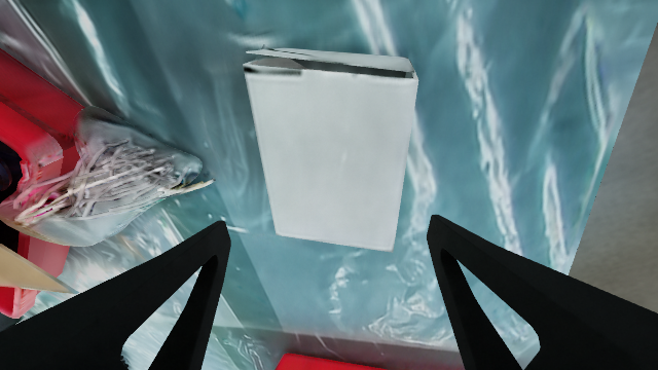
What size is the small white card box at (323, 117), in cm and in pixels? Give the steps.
Actual span ≈ 11.7 cm
Edge pixels: (306, 239), (333, 51)
Span in pixels = sqrt((333 - 306)^2 + (239 - 51)^2) = 190 px
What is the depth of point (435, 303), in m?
0.28
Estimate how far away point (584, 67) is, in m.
0.15
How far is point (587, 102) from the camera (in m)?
0.16
